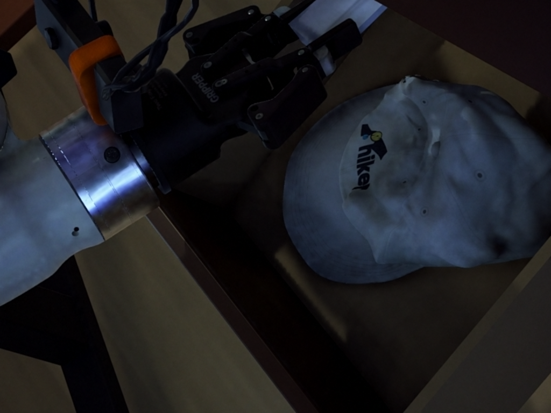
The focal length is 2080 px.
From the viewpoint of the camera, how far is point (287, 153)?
1652 mm

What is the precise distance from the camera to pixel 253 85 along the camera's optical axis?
143.8cm

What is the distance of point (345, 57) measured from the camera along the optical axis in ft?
5.374

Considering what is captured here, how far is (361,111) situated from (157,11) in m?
1.693

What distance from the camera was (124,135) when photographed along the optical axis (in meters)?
1.426

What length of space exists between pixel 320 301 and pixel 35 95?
184.9cm

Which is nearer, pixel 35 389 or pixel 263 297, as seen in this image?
pixel 263 297

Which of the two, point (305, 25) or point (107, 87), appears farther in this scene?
point (305, 25)

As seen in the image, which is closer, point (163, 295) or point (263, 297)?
point (263, 297)

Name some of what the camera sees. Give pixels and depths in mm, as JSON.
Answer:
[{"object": "cap", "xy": [369, 192], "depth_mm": 1522}]

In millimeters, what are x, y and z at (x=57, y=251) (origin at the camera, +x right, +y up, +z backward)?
(-149, -31, -1423)

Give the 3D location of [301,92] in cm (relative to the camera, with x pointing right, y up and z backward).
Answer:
(1.8, 7.8, -141.8)

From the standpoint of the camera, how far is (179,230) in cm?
155.2

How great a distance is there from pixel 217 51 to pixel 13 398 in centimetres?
183.7

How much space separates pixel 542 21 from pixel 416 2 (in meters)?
0.100

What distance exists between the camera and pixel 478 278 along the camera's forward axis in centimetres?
150.2

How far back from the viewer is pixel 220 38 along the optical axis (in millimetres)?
1513

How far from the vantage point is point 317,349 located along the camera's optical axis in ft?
5.020
